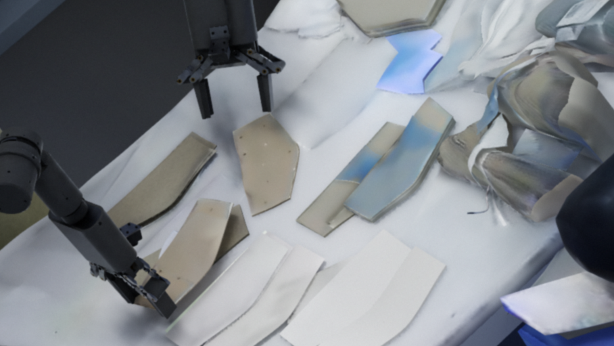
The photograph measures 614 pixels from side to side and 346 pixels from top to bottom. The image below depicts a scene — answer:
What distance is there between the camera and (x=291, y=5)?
3.481 metres

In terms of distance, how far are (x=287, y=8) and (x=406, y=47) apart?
27.0 centimetres

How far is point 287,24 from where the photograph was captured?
11.329 ft

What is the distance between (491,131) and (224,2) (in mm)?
459

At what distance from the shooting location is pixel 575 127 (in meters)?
2.888

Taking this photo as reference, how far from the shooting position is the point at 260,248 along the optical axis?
314.7cm

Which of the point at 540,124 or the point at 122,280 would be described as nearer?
the point at 540,124

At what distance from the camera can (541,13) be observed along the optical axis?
10.060 ft

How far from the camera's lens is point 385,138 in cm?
317.8

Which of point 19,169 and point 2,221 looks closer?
point 19,169

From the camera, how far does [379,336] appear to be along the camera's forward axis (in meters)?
2.930

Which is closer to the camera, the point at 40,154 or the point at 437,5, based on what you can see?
the point at 40,154

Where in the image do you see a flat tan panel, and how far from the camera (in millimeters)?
[178, 268], 3164 millimeters

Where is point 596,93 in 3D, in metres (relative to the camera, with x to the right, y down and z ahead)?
(0.370, -0.102, 2.904)

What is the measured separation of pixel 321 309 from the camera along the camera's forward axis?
118.60 inches

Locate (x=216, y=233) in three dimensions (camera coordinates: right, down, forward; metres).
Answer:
(-0.127, 0.084, 3.175)

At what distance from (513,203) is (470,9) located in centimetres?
38.6

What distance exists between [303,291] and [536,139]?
0.373 metres
